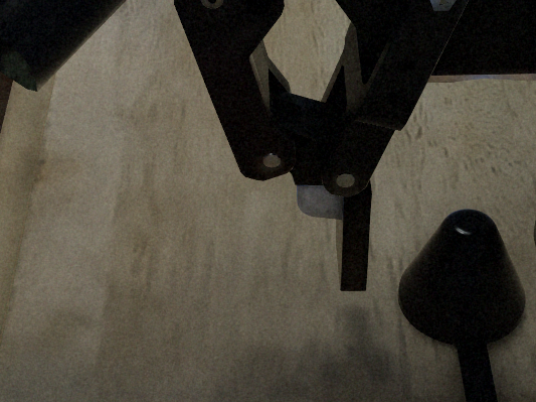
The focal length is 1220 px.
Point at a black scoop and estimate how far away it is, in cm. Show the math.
Pixel: (480, 274)
Opposite edges: (431, 338), (518, 276)
Span in the image = √((518 - 431)² + (338 - 276)²) = 107 px
Physical span ≈ 3.0 cm
Depth = focal length × physical span / span in the image = 1220 × 3.0 / 107 = 34.2 cm
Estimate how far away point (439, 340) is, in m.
0.34
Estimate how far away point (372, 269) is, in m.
0.36
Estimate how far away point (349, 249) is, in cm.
31.5
